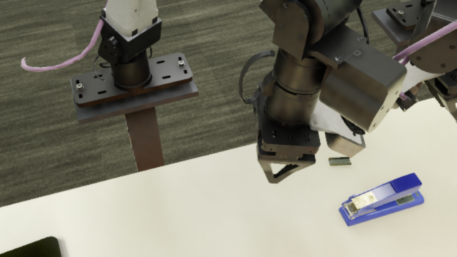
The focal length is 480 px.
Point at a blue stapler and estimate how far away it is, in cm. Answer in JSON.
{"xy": [375, 198], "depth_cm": 67.2}
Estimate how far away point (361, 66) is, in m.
0.44
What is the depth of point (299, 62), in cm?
47.1
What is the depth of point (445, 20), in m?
0.48
